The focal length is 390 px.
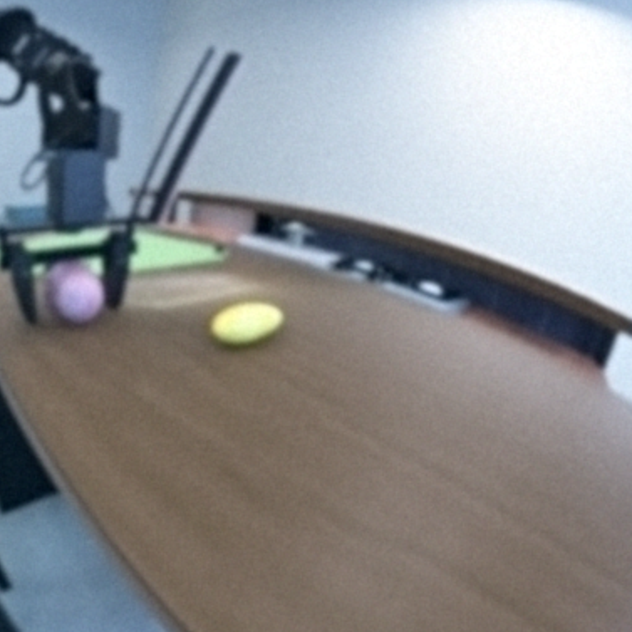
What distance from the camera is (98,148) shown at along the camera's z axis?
7.75 inches

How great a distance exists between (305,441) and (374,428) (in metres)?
0.040

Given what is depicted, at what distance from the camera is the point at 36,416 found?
13.2 centimetres

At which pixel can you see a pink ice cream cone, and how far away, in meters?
(67, 289), 0.210 meters

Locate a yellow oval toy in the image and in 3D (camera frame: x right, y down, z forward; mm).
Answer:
[238,331], at (-46, 9, 234)

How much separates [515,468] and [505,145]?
1.545 m

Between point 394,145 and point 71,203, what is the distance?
1.665 metres

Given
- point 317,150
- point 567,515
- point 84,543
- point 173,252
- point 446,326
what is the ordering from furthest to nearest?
1. point 317,150
2. point 84,543
3. point 173,252
4. point 446,326
5. point 567,515

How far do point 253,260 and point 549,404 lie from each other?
404 mm

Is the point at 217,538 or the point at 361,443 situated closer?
the point at 217,538

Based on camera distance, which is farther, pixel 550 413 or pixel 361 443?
pixel 550 413

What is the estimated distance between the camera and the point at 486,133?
138.3cm

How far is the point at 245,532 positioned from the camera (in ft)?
0.349

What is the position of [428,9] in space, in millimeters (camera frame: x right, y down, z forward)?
(572, -1385, 1373)

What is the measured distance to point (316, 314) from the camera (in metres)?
0.342

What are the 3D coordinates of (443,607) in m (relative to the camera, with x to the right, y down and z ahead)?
(0.044, 0.083, 0.091)

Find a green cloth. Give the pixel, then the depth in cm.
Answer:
[150, 252], 48.7 cm

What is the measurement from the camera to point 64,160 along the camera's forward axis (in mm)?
176

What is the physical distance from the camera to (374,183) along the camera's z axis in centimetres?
171.0

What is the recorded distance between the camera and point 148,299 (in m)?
0.304
